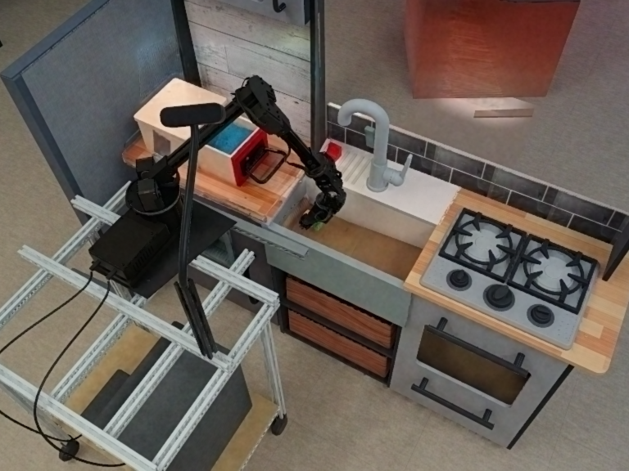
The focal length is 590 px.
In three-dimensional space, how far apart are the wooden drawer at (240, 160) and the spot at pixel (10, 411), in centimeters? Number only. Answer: 94.8
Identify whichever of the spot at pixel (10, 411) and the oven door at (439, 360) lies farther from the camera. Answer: spot at pixel (10, 411)
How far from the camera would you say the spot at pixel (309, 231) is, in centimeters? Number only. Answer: 136.3
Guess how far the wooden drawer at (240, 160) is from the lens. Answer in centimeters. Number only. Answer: 125.6
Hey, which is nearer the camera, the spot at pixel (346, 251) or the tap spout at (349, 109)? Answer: tap spout at (349, 109)
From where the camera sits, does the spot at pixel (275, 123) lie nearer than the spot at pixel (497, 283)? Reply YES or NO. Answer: YES
